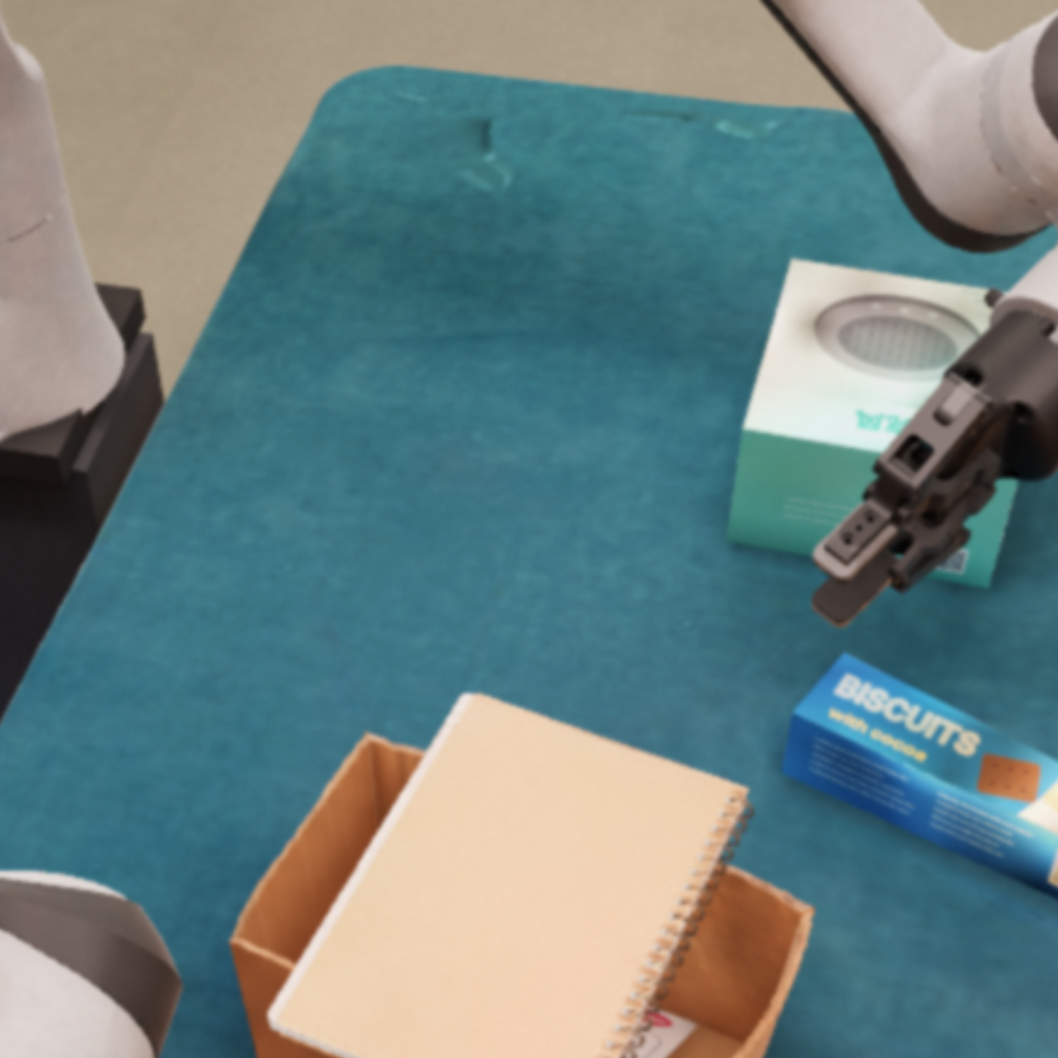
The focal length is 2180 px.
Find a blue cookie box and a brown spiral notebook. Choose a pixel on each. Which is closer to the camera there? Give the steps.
Blue cookie box: pixel (915, 786), depth ≈ 120.8 cm
Brown spiral notebook: pixel (487, 959), depth ≈ 100.2 cm
Depths: 100.2 < 120.8
Closer to the camera: brown spiral notebook
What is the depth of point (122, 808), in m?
1.249
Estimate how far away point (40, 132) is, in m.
1.300
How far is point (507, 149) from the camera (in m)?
1.643
